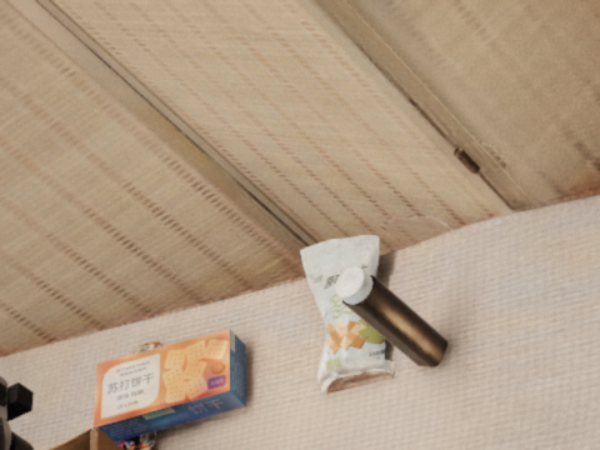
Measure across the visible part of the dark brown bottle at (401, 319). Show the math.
Actual span ~ 4.7 cm
Endpoints: (385, 338), (411, 308)
Span in pixels = sqrt((411 - 385)**2 + (338 - 308)**2) = 40 px
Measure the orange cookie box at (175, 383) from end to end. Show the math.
Actual span ~ 20.5 cm
Endpoints: (95, 405), (246, 365)
Span in pixels = sqrt((246 - 95)**2 + (405 - 365)**2) = 156 px
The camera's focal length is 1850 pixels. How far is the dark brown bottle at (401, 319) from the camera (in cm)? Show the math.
Distance = focal length * actual span / span in pixels = 1850 * 4.7 / 40 = 217.4 cm
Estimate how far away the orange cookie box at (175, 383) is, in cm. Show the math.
Distance = focal length * actual span / span in pixels = 1850 * 20.5 / 156 = 243.1 cm
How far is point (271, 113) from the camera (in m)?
2.33
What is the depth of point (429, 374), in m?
2.16
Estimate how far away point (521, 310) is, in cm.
213.7
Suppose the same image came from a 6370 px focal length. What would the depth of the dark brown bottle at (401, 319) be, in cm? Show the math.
Distance = focal length * actual span / span in pixels = 6370 * 4.7 / 40 = 748.5 cm
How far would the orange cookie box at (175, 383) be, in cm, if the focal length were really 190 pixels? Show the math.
Distance = focal length * actual span / span in pixels = 190 * 20.5 / 156 = 25.0 cm
